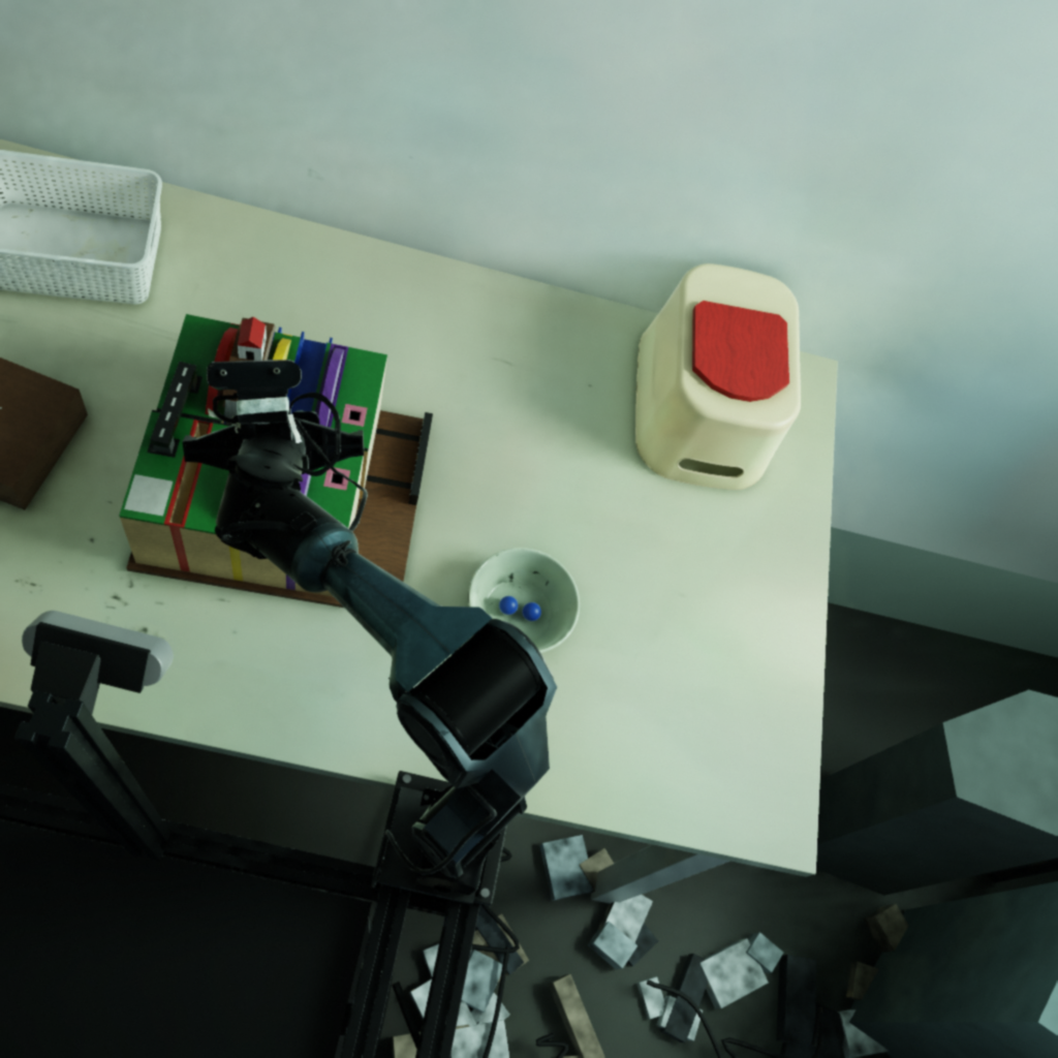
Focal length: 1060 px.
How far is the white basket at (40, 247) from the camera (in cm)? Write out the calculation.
True size ≈ 16.4 cm
Edges: (68, 297), (83, 161)
Size in pixels = √((83 - 68)² + (297 - 161)²) = 137 px
Distance = focal length × true size / size in pixels = 1060 × 16.4 / 137 = 126.9 cm
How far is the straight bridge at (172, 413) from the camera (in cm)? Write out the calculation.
True size ≈ 10.0 cm
Edges: (159, 451), (190, 363)
Size in pixels = √((190 - 159)² + (451 - 363)²) = 93 px
Distance = focal length × true size / size in pixels = 1060 × 10.0 / 93 = 114.0 cm
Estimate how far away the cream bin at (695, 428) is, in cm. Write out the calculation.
True size ≈ 27.7 cm
Edges: (715, 487), (723, 265)
Size in pixels = √((723 - 715)² + (487 - 265)²) = 222 px
Distance = focal length × true size / size in pixels = 1060 × 27.7 / 222 = 132.3 cm
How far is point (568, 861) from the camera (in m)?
1.848
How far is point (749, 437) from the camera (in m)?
1.262
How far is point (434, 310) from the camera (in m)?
1.395
